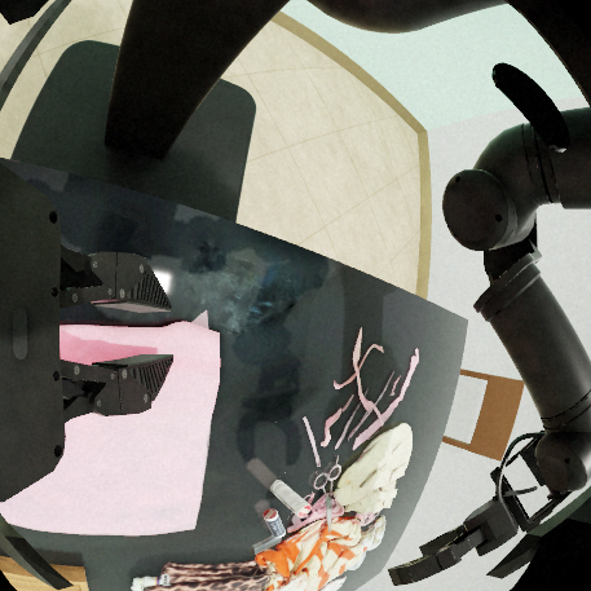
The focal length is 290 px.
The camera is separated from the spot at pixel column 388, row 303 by 43.3 centimeters.
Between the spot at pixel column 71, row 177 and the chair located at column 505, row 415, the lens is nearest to the spot at pixel column 71, row 177.
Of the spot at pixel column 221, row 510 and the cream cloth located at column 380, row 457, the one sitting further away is the cream cloth located at column 380, row 457.
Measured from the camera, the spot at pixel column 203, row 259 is 24.9 centimeters away.
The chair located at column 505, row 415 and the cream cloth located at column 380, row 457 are 108.5 centimeters apart.
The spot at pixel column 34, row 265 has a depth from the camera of 5.3 centimeters.
